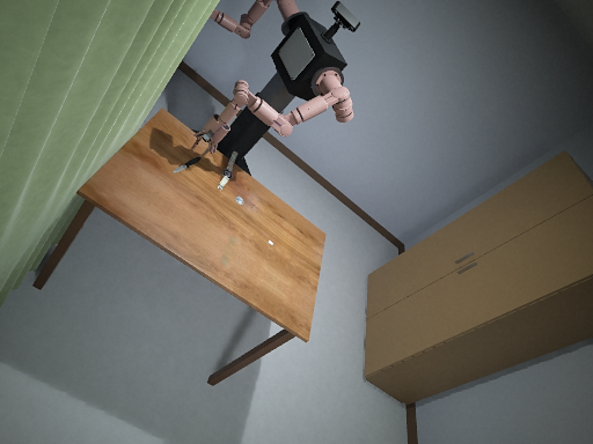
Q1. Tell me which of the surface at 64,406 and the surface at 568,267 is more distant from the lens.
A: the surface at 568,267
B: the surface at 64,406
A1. A

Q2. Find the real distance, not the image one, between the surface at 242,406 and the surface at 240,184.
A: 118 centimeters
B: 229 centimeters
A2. A

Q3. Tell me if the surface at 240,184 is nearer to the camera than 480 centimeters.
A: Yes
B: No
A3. A

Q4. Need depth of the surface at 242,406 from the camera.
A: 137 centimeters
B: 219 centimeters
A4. B

